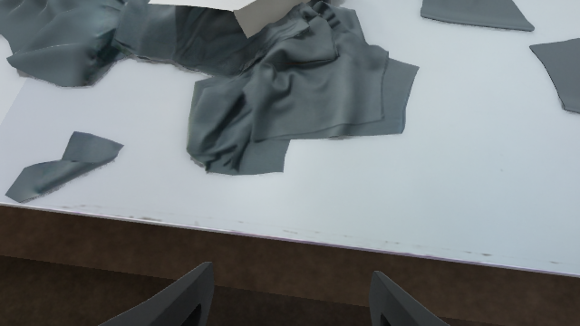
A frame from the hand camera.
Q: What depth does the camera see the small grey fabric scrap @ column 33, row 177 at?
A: The range from the camera to the small grey fabric scrap @ column 33, row 177 is 31 centimetres.
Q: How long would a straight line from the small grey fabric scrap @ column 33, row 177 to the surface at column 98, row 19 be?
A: The distance separating the small grey fabric scrap @ column 33, row 177 and the surface at column 98, row 19 is roughly 21 centimetres.
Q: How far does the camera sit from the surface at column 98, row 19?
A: The surface at column 98, row 19 appears at a camera distance of 37 centimetres.
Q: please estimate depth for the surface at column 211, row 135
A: The distance between the lens and the surface at column 211, row 135 is 32 centimetres.
